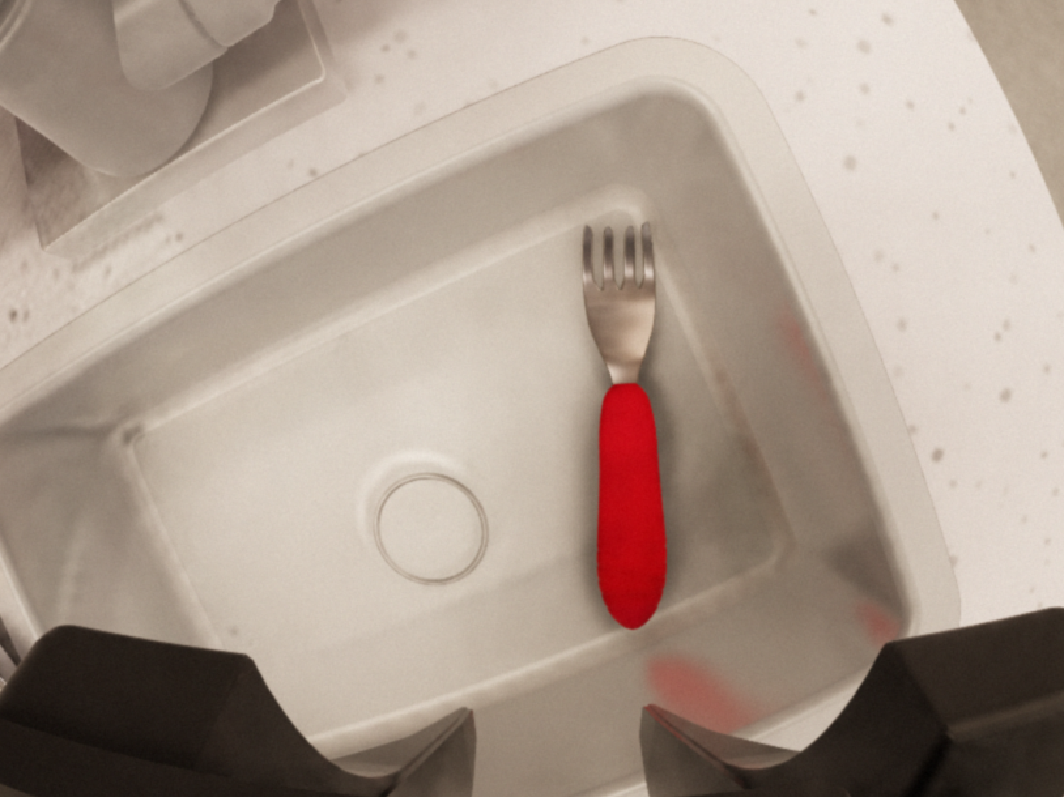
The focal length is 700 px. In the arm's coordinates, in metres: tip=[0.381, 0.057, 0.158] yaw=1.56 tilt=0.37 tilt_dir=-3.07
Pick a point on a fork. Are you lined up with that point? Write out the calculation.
Fork: at (633, 447)
Spot straight below the gripper: (561, 597)
Offset right in the picture ~ 0.022 m
Offset up in the picture ~ 0.053 m
Picture right, in the arm's axes = (cos(yaw), sin(yaw)) = (cos(1.56), sin(1.56)) = (0.011, 1.000)
Picture up, in the arm's axes = (-sin(yaw), cos(yaw)) = (-1.000, 0.011)
Move = offset right * picture right + offset up * picture up = 0.022 * (0.011, 1.000) + 0.053 * (-1.000, 0.011) = (-0.053, 0.023) m
New position = tip + move = (0.381, 0.057) + (-0.053, 0.023) = (0.328, 0.080) m
Distance to move = sqrt((-0.053)**2 + 0.023**2) = 0.058 m
Lined up (within 0.02 m)? 0.058 >= 0.02, so no
